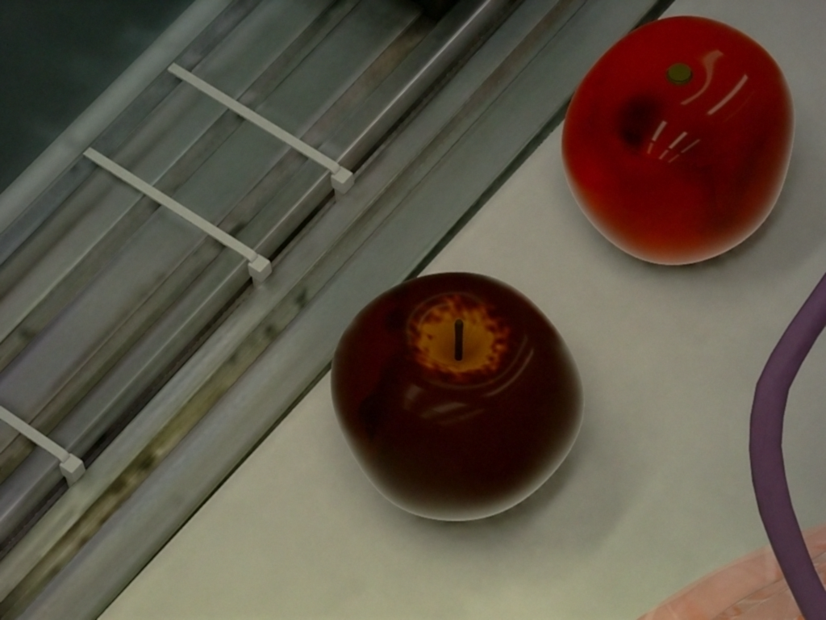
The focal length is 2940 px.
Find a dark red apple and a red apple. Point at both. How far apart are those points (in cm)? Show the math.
Dark red apple: pixel (421, 391), depth ≈ 90.4 cm
Red apple: pixel (690, 115), depth ≈ 96.4 cm
Offset in the image plane ≈ 12.5 cm
Depth offset = 96.4 - 90.4 = 6.0 cm
Straight-line distance = √(offset in the image plane² + depth offset²) = √(12.5² + 6.0²) = 13.9 cm
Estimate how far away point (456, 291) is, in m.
0.928
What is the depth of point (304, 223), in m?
1.072
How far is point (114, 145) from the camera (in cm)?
107.8
